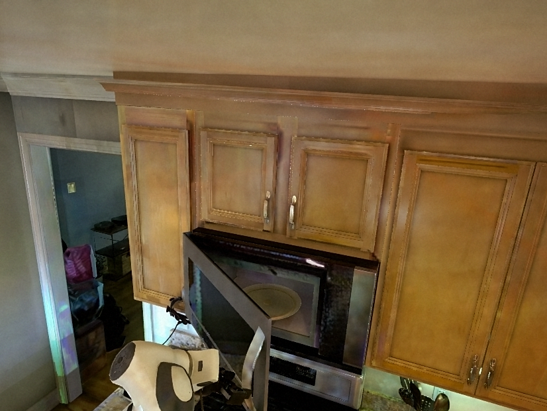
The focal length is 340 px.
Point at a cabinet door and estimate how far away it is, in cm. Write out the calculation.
Position in the image: (244, 179)
Opposite edges: (234, 225), (238, 131)
Apparent size = √((238 − 234)² + (225 − 131)²) = 94 px
Physical size ≈ 36.9 cm
Distance from the camera = focal length × physical size / apparent size = 340 × 36.9 / 94 = 133.5 cm
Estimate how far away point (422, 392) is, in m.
1.609
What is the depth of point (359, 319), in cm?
117.3
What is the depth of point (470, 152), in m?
1.010
